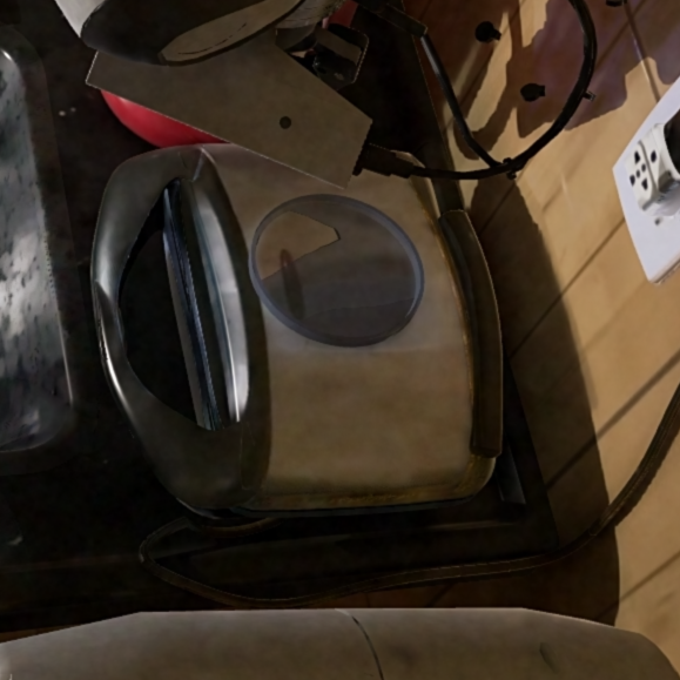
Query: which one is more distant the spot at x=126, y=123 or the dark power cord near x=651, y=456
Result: The spot at x=126, y=123
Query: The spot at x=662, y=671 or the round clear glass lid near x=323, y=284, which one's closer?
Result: The spot at x=662, y=671
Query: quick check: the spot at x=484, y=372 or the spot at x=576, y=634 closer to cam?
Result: The spot at x=576, y=634
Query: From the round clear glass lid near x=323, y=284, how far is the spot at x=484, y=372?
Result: 0.106 m
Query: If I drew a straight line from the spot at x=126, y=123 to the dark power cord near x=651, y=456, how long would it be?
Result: 0.412 m
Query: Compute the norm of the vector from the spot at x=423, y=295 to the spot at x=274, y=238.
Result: 0.093 m
